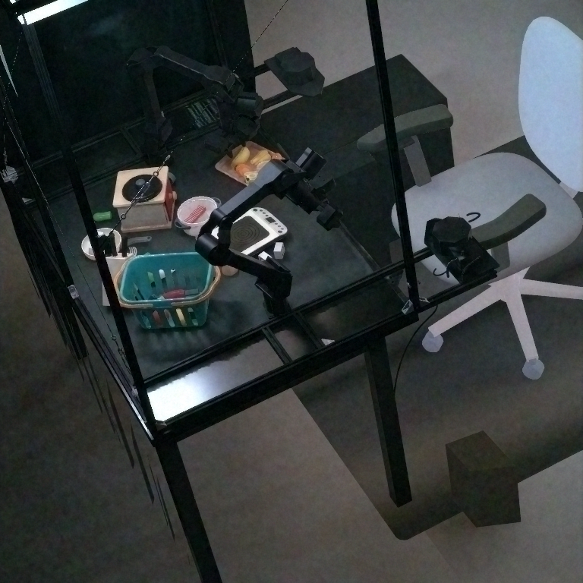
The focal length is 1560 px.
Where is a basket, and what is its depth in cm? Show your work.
Location: (137, 267)
Opposite edges: (165, 253), (169, 327)
Size in the image = √((169 - 165)² + (327 - 253)²) = 74 px
True size ≈ 19.9 cm
Distance = focal length × true size / size in the image = 1560 × 19.9 / 74 = 419.5 cm
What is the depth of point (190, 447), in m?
4.847
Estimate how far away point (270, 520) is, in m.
4.598
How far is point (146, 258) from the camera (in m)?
4.161
